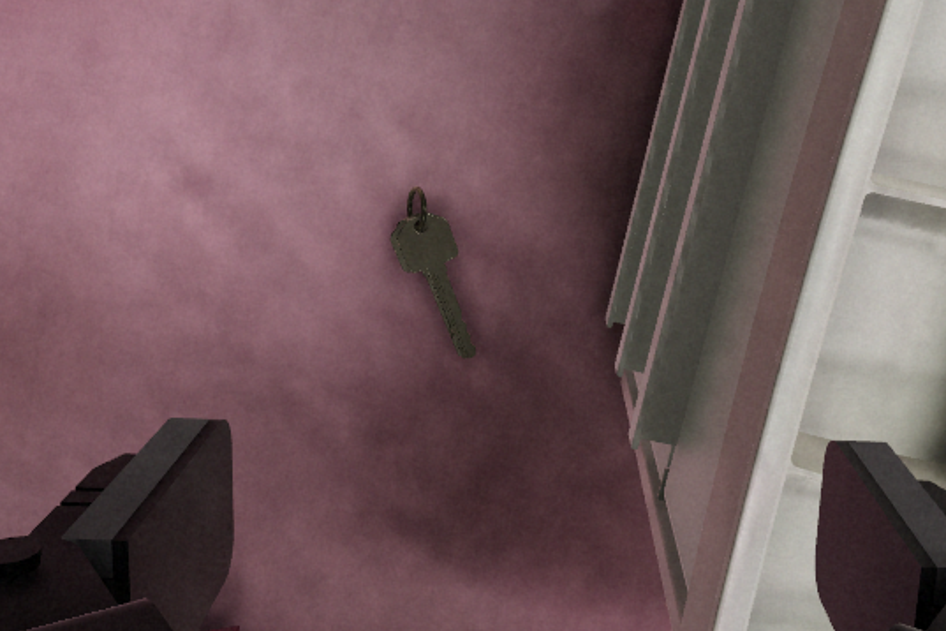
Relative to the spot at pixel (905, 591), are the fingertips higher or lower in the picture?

Higher.

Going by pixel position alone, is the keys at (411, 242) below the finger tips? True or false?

False.

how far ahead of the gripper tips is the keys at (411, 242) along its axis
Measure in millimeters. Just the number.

276

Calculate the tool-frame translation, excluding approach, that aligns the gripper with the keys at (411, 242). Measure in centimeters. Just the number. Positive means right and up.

-4.6, -2.3

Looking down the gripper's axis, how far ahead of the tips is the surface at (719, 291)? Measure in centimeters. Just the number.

16.1

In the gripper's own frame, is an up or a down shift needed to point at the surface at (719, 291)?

down

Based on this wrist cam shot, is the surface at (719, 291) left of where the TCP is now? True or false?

False.

